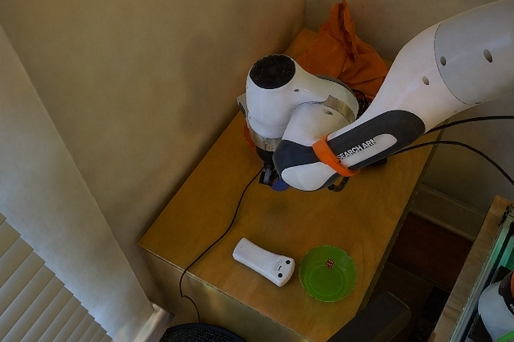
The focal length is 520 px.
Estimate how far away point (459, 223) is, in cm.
198.0
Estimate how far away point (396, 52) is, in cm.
153.5
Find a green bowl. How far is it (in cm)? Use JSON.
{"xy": [317, 279], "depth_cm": 109.9}
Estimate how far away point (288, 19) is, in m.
1.484
